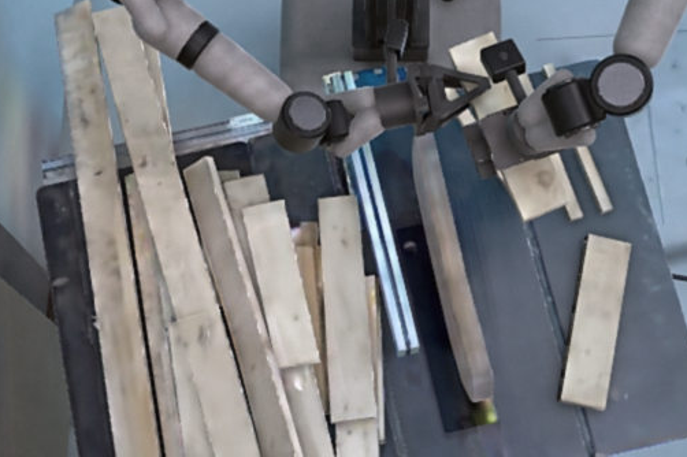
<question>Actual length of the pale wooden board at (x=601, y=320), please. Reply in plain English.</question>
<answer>Based on the photo, the length of the pale wooden board at (x=601, y=320) is estimated at 0.8 ft.</answer>
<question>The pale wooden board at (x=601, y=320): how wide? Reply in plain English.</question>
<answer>A gripper closing on the pale wooden board at (x=601, y=320) needs an opening of about 0.2 ft.</answer>
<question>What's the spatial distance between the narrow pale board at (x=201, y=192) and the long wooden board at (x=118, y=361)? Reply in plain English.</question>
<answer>The direct distance between the narrow pale board at (x=201, y=192) and the long wooden board at (x=118, y=361) works out to 0.9 ft.</answer>
